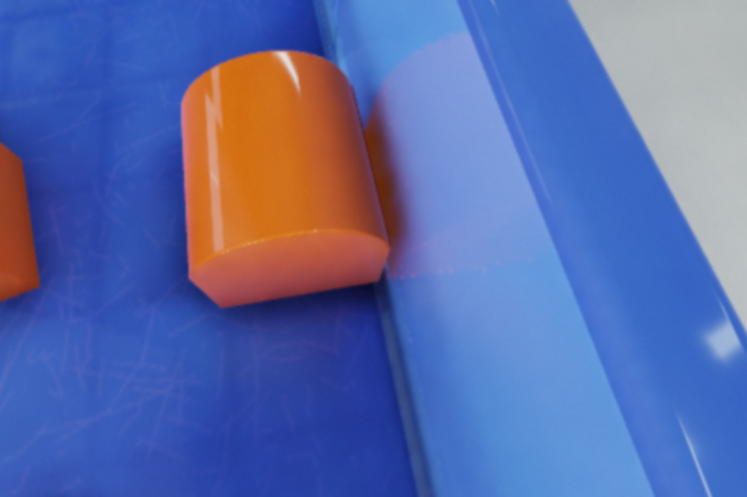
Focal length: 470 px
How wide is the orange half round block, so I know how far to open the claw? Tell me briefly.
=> Roughly 2.9 centimetres.
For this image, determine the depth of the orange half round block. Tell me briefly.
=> Estimated at 6.8 centimetres.
